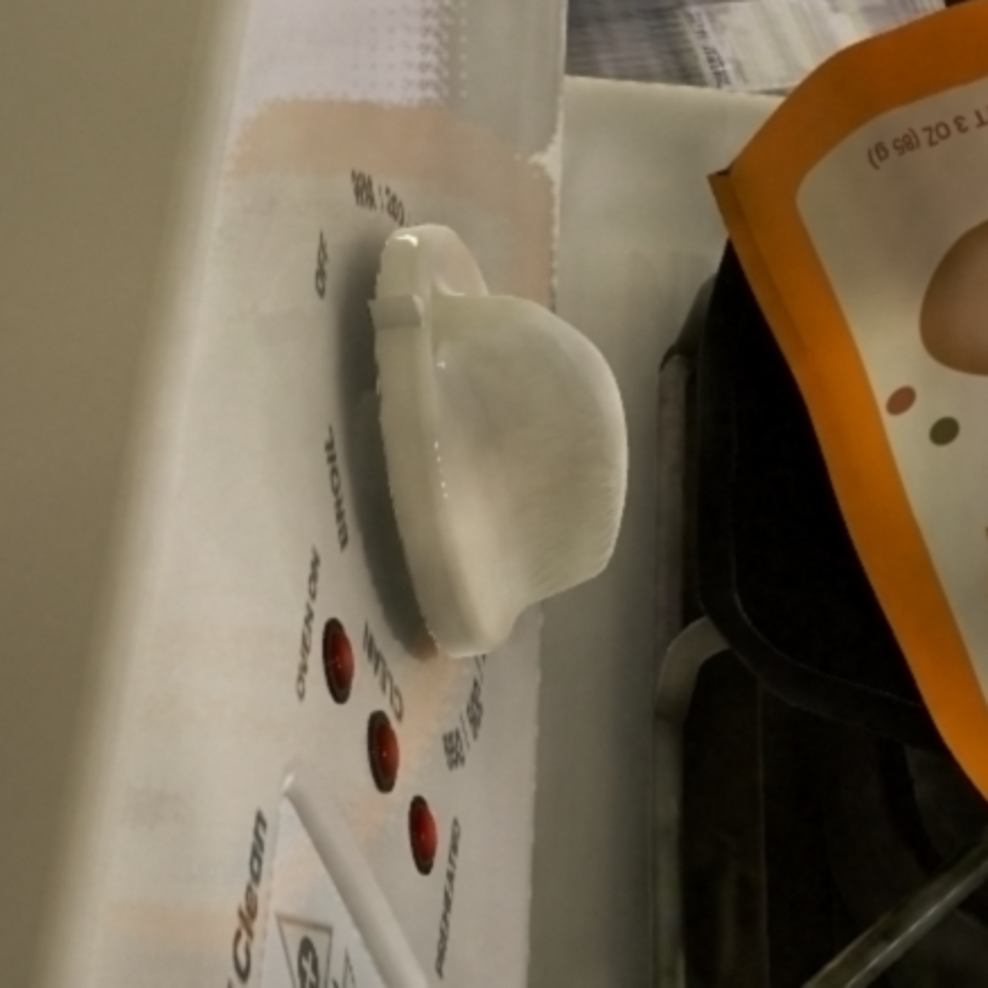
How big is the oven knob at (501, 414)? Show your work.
True size ≈ 4.5 cm
Endpoints: (481, 275), (531, 622)
Size in pixels = √((531 − 481)² + (622 − 275)²) = 351 px
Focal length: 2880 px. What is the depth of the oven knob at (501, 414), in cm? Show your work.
Depth = focal length × true size ÷ size in pixels = 2880 × 4.5 ÷ 351 = 36.9 cm
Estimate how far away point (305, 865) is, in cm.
30.1
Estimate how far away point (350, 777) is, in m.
0.313
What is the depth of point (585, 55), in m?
0.966
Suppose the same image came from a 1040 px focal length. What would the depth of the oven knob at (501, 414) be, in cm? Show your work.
Depth = focal length × true size ÷ size in pixels = 1040 × 4.5 ÷ 351 = 13.3 cm
